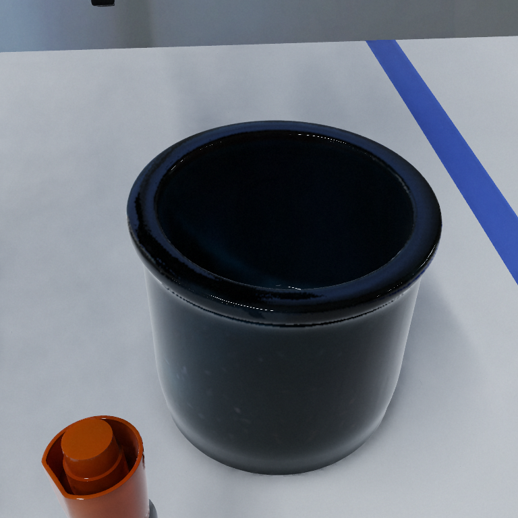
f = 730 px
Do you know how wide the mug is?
approx. 0.094 m
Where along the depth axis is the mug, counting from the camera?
approx. 0.218 m
